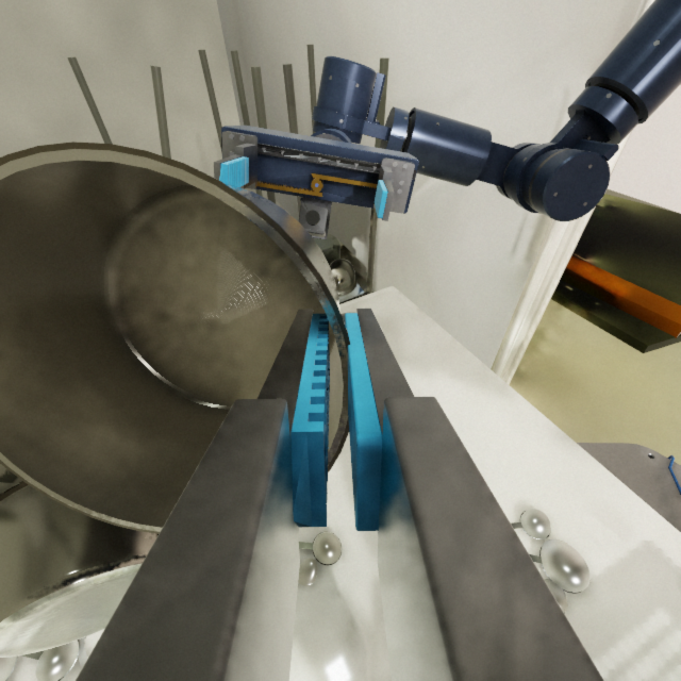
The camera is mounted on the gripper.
How far ahead of the fingertips is the measuring spoon @ (568, 563), measured along the gripper's pointing direction? Reply in plain English.
4.5 inches forward.

Determine the left-right offset of the measuring spoon @ (568, 563) from the fingertips. Reply in plain English.
7.7 inches right, roughly.

Looking through the wrist camera, do I go up or down to face the measuring spoon @ (568, 563) head-on? Reply in plain English.
Down, as the camera sees it.

